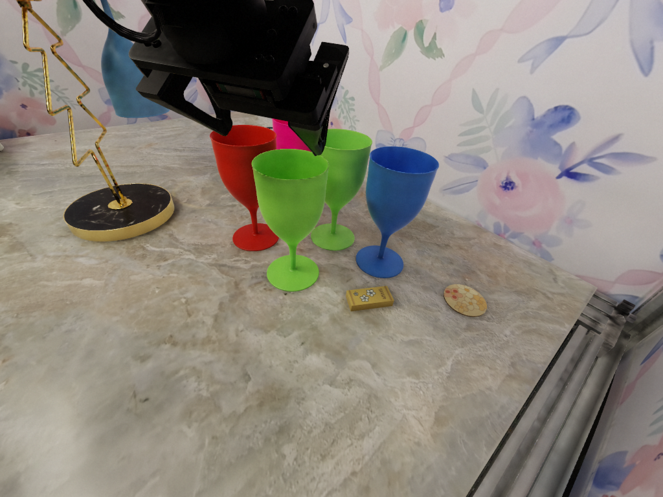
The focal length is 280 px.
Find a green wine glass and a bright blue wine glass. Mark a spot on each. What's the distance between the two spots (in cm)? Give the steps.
Green wine glass: at (298, 191), depth ~ 28.7 cm
Bright blue wine glass: at (388, 166), depth ~ 38.6 cm
Offset across the image ~ 12.4 cm
Depth offset = 38.6 - 28.7 = 9.9 cm
Distance = sqrt(offset across the image**2 + depth offset**2) = sqrt(12.4**2 + 9.9**2) = 15.9 cm
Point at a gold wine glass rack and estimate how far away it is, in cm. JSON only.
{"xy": [153, 207], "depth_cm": 48.1}
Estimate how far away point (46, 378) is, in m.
0.28
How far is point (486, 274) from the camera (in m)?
0.44
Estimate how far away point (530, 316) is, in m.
0.38
